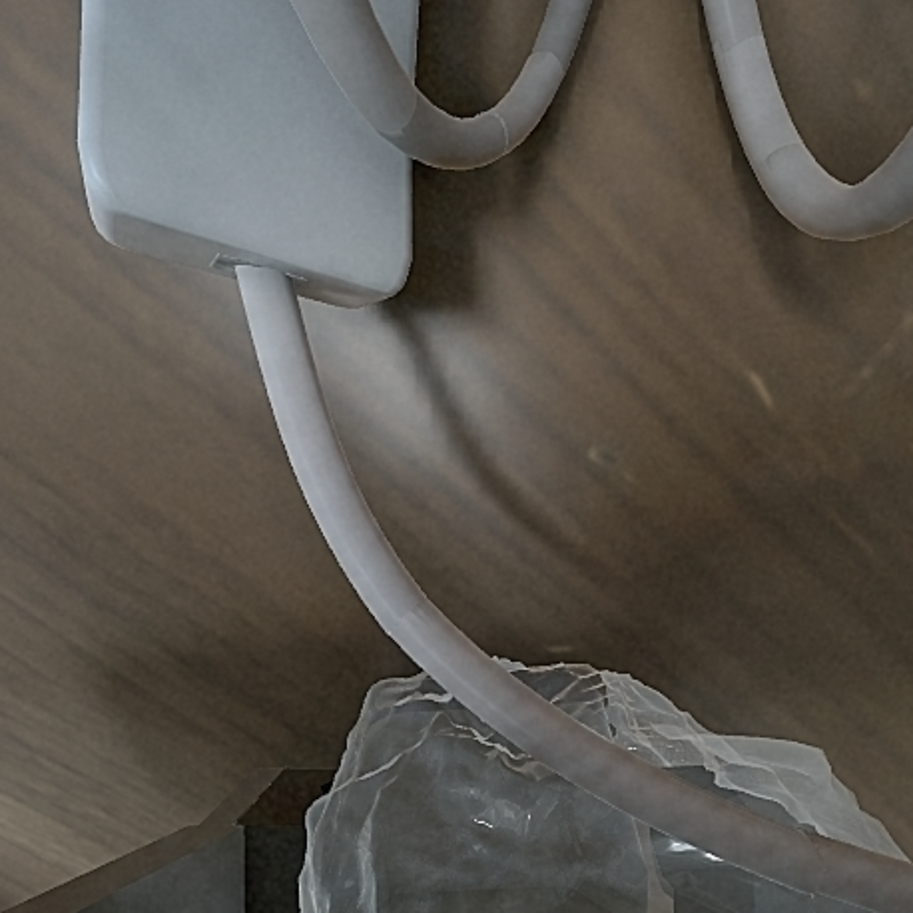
How far to the side of the end effector does the spot at (178, 824) lie? Use centimetres. Round it.
Left by 7 cm.
Determine how far the end effector tips are from the spot at (890, 780). Use centimetres. Round it.
About 8 cm.
How far are the gripper fingertips from the spot at (190, 794)? Use centimetres. Round it.
About 7 cm.
What depth does the camera see the spot at (178, 824) at? Use centimetres. Round it.
About 10 cm.
